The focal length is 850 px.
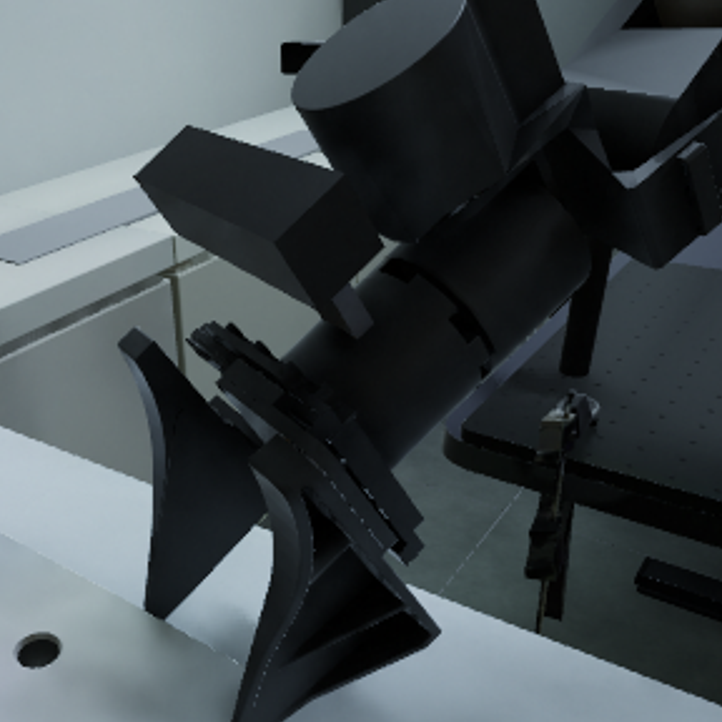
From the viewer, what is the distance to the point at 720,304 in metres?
0.960

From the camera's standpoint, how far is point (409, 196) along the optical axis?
27.5cm

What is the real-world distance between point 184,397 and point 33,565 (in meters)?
0.120

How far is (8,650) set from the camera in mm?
311

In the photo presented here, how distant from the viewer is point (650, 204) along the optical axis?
299 millimetres

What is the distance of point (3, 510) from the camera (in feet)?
1.432

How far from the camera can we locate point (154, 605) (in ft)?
1.109

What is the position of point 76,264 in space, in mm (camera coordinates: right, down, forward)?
(-410, -135, 1194)

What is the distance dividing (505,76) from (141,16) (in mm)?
1702

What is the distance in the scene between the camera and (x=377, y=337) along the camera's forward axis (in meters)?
0.290

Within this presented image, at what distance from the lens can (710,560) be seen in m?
1.813

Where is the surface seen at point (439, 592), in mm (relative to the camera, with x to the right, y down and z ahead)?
(149, 462, 1675)

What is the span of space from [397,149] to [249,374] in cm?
7.9

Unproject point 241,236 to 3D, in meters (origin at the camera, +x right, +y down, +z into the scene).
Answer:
(-0.033, -0.032, 0.234)

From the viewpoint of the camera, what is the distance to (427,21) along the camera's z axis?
0.867ft
